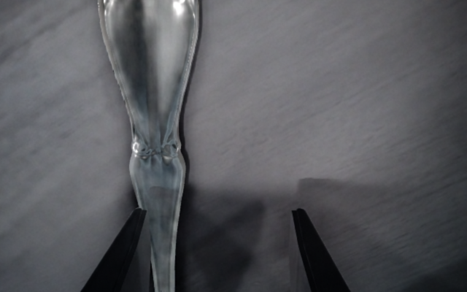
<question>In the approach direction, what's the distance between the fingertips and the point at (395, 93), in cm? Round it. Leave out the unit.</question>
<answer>1</answer>
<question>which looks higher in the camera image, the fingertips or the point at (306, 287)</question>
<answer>the fingertips</answer>
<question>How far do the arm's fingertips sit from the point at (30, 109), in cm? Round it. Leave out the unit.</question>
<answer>5</answer>
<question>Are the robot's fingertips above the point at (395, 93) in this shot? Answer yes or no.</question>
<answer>no</answer>
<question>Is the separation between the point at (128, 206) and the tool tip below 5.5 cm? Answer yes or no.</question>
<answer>yes</answer>
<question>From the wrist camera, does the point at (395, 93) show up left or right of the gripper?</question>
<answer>right</answer>
